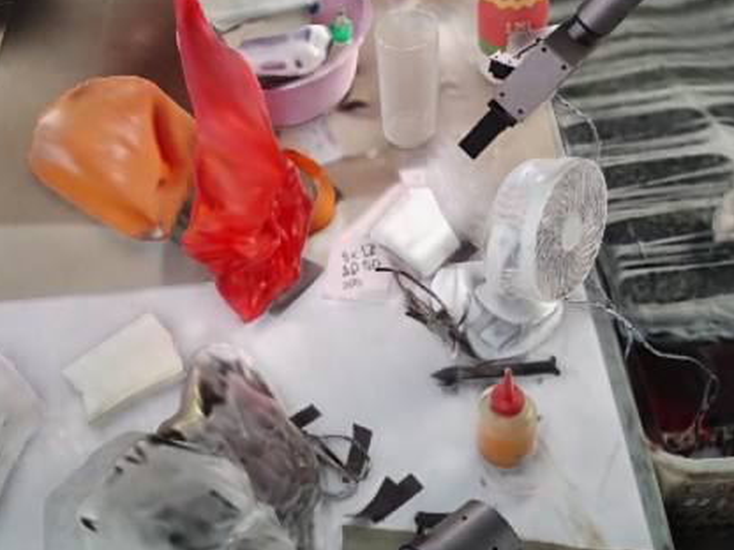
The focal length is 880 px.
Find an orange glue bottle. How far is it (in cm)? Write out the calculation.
Position in the image: (496, 434)
Edge pixels: (475, 426), (538, 426)
Size in the image = 538 - 475 = 63 px
True size ≈ 6.3 cm
Depth = focal length * true size / size in the image = 880 * 6.3 / 63 = 88.0 cm
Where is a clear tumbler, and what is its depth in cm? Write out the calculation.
Position in the image: (399, 69)
Edge pixels: (406, 9), (406, 147)
Size in the image = 147 - 9 = 138 px
True size ≈ 19.5 cm
Depth = focal length * true size / size in the image = 880 * 19.5 / 138 = 124.3 cm
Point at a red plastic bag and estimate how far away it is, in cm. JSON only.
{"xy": [247, 203], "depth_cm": 98.4}
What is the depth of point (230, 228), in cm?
102.7
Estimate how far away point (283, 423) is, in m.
0.975
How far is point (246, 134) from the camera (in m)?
0.984
